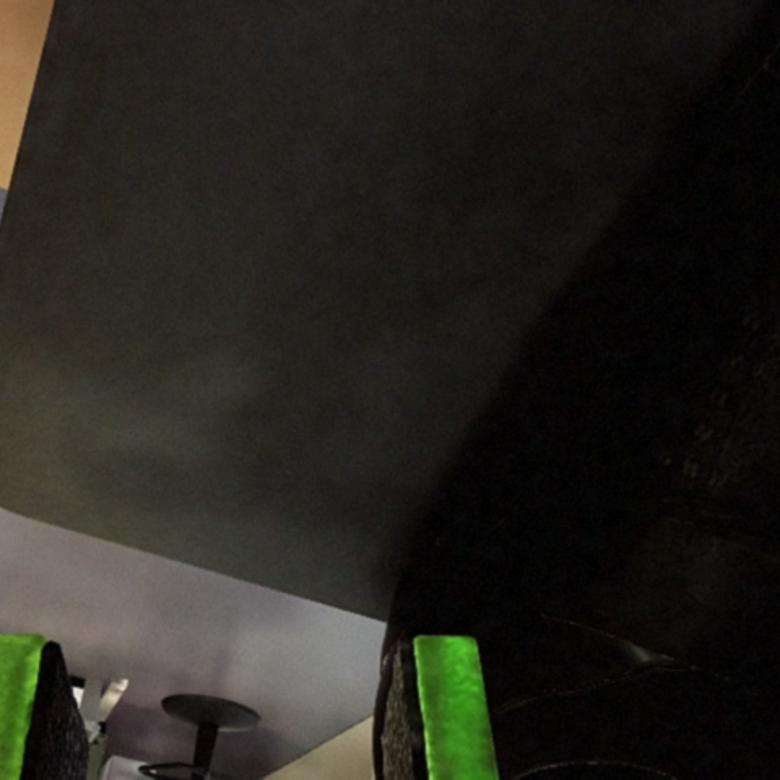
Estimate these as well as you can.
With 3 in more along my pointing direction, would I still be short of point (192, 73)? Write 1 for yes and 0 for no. 1
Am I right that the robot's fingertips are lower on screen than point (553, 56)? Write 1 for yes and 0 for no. 1
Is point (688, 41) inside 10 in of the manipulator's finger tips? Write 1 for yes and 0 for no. 1
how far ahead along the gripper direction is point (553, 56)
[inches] 4.3
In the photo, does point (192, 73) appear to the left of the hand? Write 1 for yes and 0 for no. 1
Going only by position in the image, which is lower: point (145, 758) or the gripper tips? point (145, 758)
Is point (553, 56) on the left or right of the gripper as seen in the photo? right
